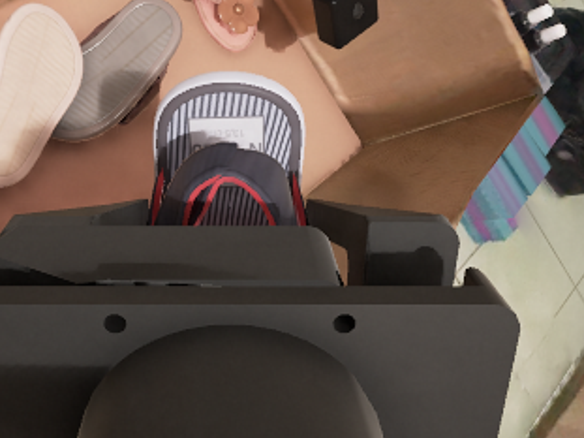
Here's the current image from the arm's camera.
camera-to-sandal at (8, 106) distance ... 41 centimetres
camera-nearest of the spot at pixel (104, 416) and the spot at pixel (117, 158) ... the spot at pixel (104, 416)
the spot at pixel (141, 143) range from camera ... 51 centimetres
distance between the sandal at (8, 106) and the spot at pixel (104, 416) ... 37 centimetres
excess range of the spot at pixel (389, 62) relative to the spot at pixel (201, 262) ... 42 centimetres
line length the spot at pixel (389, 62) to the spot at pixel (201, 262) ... 45 centimetres
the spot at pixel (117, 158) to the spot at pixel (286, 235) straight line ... 40 centimetres
